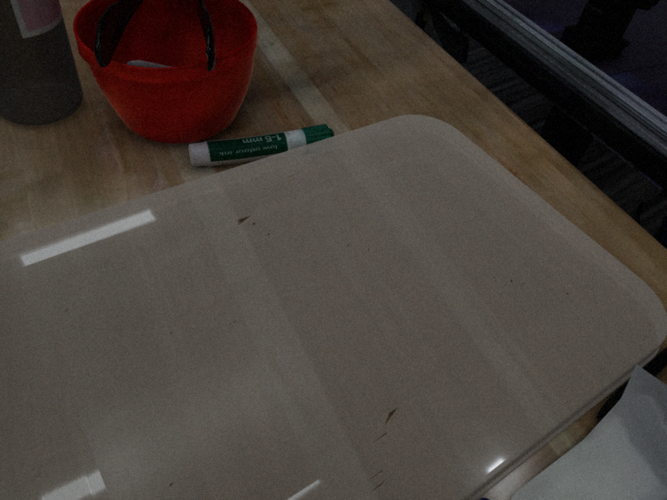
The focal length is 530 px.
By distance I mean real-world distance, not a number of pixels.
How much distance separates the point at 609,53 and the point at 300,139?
20.39 inches

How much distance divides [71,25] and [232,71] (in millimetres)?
259

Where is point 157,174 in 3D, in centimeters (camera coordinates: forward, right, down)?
(41.8, -13.8, -6.0)

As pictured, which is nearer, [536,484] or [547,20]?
[536,484]

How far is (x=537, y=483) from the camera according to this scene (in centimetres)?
28.5

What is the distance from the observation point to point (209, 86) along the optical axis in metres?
0.400

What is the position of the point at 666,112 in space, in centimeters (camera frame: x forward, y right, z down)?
(65.6, 41.0, -17.0)

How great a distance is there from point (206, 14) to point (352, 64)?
22.7cm

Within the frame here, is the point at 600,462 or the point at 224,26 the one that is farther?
the point at 224,26

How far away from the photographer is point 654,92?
2.253 feet

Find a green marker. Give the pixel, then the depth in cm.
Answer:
(237, 154), 42.8 cm

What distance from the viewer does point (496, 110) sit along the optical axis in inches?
21.12

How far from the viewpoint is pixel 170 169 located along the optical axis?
42.3cm

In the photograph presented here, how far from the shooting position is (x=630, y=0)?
0.655 meters

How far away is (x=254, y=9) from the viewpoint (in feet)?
2.037

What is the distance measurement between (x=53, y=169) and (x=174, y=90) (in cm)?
11.4

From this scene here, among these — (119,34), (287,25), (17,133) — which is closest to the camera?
(119,34)

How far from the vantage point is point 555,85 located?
0.689 metres
